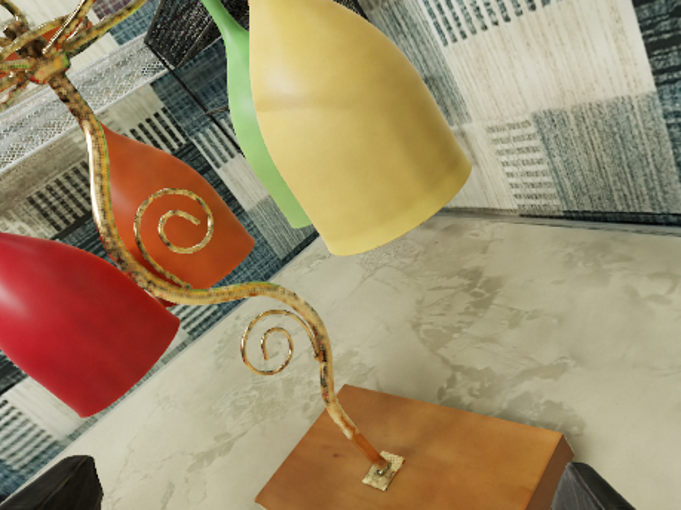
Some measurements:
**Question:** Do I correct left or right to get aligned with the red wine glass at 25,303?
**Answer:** Left.

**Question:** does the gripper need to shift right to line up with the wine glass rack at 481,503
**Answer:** Yes.

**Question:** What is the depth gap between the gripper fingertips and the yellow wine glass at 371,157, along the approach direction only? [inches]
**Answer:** ~6in.

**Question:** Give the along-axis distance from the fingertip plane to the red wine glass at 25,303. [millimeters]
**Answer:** ~168mm.

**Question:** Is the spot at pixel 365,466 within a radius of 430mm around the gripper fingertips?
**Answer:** Yes.

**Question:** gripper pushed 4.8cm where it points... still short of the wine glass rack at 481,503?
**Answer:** Yes.

